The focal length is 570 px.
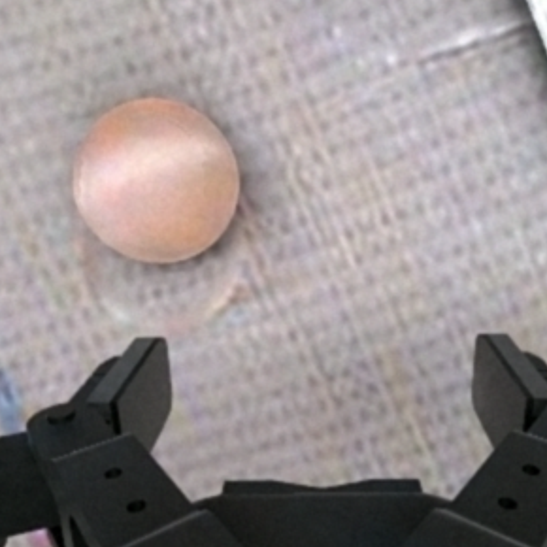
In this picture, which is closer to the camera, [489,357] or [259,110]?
[489,357]

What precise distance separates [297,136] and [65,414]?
16.7 centimetres

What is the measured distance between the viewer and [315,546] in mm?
74

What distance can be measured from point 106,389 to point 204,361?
0.451 ft

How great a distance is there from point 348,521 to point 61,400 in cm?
21.6

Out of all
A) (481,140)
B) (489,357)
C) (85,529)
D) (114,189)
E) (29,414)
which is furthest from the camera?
(29,414)

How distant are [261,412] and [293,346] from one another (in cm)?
3.4

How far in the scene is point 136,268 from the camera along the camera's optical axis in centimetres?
25.5

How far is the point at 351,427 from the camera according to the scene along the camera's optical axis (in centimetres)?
25.5

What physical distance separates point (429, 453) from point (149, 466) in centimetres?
20.0

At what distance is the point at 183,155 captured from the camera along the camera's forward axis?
0.203m

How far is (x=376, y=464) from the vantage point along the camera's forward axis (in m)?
0.256

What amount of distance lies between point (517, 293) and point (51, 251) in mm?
204

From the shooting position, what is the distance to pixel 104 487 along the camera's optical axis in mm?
80

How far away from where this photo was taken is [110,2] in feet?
0.798

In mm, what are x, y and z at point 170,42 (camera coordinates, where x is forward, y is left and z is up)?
(243, 42, 95)

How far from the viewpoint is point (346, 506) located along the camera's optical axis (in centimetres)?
8.1

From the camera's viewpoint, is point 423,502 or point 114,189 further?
point 114,189

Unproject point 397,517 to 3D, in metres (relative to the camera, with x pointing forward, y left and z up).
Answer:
(0.078, -0.018, -0.035)

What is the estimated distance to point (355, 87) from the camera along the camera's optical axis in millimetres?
238

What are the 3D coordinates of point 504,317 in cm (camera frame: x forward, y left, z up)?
(24.4, -10.2, -2.0)

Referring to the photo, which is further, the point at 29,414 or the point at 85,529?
the point at 29,414

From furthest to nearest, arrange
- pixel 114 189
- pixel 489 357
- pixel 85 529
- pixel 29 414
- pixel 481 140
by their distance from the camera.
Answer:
pixel 29 414 → pixel 481 140 → pixel 114 189 → pixel 489 357 → pixel 85 529
